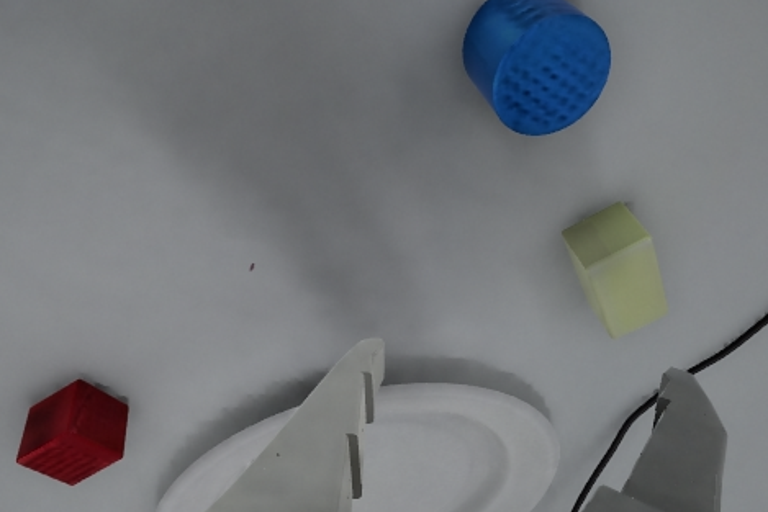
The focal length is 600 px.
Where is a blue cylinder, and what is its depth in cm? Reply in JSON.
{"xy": [542, 62], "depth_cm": 12.3}
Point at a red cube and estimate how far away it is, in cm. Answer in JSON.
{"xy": [64, 442], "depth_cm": 16.9}
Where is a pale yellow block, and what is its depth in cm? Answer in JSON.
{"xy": [605, 265], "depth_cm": 17.4}
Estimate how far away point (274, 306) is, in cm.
18.1
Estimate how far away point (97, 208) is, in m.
0.15
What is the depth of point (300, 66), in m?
0.13
